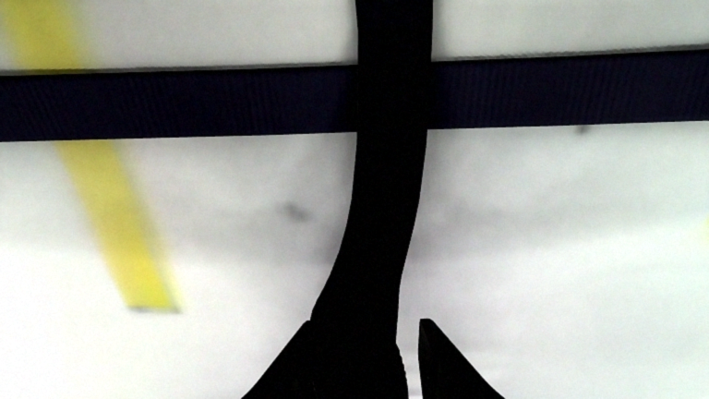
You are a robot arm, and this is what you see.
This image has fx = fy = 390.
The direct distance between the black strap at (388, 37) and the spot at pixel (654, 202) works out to 0.092 m.
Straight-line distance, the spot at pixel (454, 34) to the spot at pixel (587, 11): 0.029 m.
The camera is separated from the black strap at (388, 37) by 0.086 m.
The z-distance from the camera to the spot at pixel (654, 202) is 0.112 m.
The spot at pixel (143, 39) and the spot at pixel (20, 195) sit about 0.062 m from each other.
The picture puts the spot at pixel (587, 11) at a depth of 0.086 m.
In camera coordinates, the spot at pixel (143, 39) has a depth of 0.089 m.
